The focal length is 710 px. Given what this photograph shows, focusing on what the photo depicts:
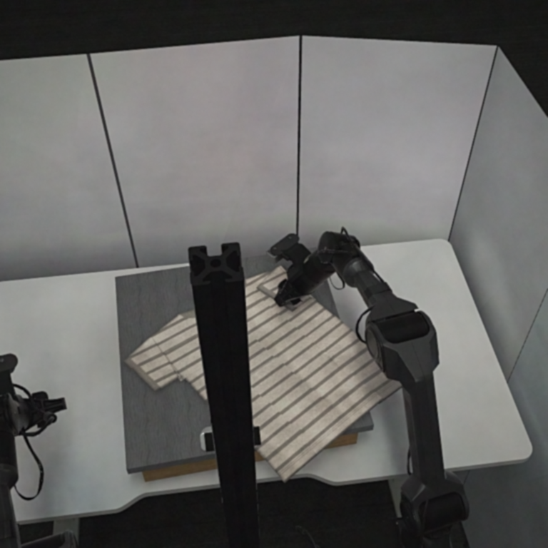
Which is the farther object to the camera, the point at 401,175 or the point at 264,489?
the point at 264,489

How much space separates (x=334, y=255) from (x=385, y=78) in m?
0.43

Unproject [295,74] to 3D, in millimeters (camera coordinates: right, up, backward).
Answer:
(44, 413, -1469)

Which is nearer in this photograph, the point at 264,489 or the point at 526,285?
the point at 526,285

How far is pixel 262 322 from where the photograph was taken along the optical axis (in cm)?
146.6

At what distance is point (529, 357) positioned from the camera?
141.1cm

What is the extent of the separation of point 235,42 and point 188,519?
1349 millimetres

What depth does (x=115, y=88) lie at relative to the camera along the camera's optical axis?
4.700 feet

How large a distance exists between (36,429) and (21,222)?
0.51 meters

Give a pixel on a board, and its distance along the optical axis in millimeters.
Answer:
(148, 427), 1313 millimeters

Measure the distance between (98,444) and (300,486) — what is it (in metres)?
0.88

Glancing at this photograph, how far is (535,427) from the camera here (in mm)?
1427

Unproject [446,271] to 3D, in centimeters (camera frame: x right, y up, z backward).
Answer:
(41.2, 0.6, -169.6)

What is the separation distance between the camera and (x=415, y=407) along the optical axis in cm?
106.8

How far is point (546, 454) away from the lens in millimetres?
1394

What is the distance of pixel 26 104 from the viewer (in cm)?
143.4

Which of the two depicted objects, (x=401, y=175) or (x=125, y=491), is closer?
(x=125, y=491)

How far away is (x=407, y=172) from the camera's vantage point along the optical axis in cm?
163.1
